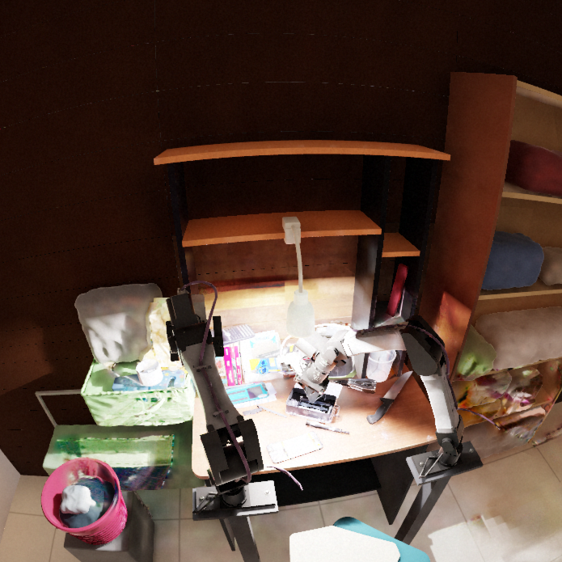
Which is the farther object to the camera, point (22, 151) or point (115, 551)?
point (115, 551)

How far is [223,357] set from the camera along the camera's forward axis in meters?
1.210

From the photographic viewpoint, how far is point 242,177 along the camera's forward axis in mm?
1042

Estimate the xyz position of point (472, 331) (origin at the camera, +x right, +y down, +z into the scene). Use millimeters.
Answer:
(752, 187, 1292)

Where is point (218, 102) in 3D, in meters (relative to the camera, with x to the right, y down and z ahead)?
(-0.175, -0.500, 0.933)

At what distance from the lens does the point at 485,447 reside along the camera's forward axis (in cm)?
149.8

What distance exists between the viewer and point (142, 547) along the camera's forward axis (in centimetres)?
113.9

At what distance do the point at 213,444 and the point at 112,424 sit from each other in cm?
79.0

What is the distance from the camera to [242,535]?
89.4 cm

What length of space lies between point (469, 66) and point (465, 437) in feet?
5.026

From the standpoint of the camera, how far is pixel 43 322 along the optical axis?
1.148 metres

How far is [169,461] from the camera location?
121.5 centimetres

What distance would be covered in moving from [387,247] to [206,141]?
1.999 feet

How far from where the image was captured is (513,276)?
42.82 inches

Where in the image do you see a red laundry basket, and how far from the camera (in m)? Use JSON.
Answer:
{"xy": [73, 468], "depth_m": 1.130}

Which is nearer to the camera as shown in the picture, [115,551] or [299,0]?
[299,0]

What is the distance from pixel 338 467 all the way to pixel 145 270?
4.108 ft

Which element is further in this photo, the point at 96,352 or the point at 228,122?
the point at 96,352
